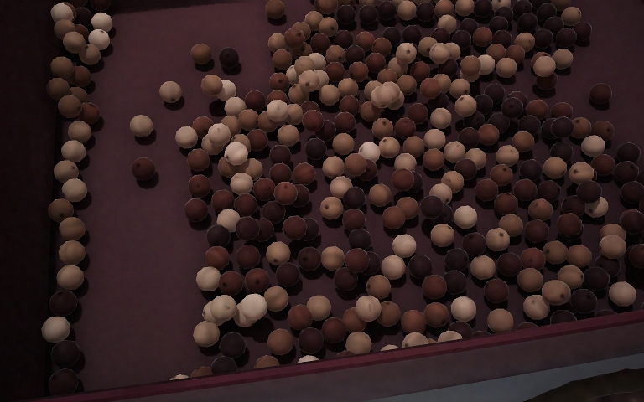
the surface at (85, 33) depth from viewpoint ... 9 in
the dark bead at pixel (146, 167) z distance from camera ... 8 in
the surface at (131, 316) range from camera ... 7 in
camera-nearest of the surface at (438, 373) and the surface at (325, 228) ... The surface at (438, 373)
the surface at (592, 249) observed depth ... 8 in
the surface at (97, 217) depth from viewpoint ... 8 in
